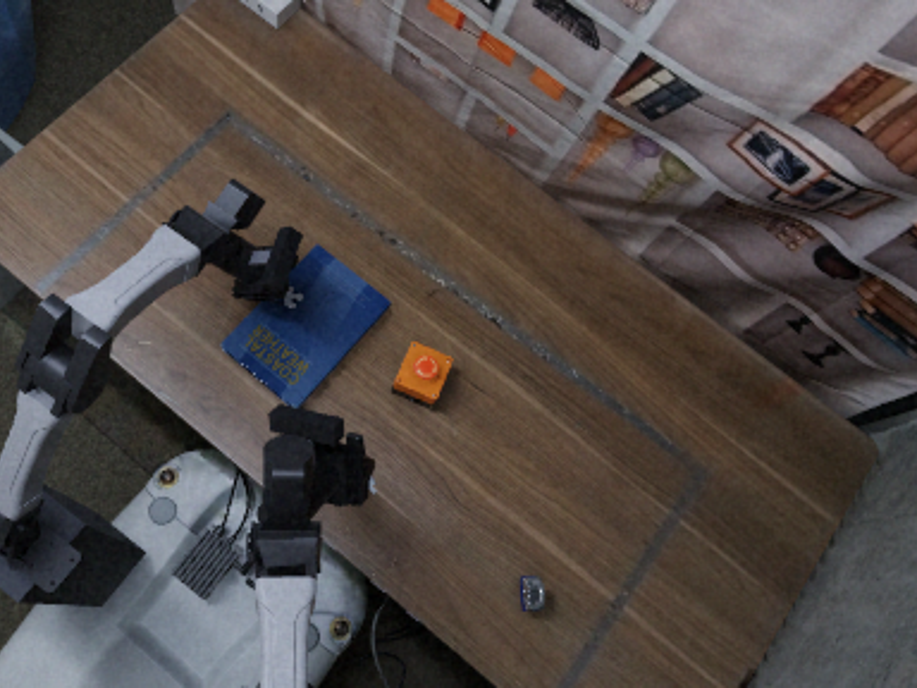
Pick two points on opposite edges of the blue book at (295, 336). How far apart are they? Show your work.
True size ≈ 24.3 cm
Edge pixels: (257, 379), (353, 272)
Size in pixels = √((353 - 257)² + (379 - 272)²) = 144 px
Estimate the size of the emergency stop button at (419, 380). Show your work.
True size ≈ 9.5 cm
Edge pixels: (410, 401), (433, 349)
Size in pixels = √((433 - 410)² + (401 - 349)²) = 57 px
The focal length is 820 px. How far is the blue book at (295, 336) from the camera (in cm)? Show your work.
Depth = focal length · true size / size in pixels = 820 · 24.3 / 144 = 138.4 cm
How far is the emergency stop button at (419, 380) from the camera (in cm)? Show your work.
Depth = focal length · true size / size in pixels = 820 · 9.5 / 57 = 136.7 cm
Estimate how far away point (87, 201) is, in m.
1.395
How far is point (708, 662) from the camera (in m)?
1.259
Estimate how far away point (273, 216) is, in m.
1.422
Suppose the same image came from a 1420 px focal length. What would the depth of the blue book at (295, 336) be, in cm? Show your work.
Depth = focal length · true size / size in pixels = 1420 · 24.3 / 144 = 239.6 cm
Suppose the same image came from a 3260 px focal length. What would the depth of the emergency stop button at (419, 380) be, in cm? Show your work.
Depth = focal length · true size / size in pixels = 3260 · 9.5 / 57 = 543.3 cm
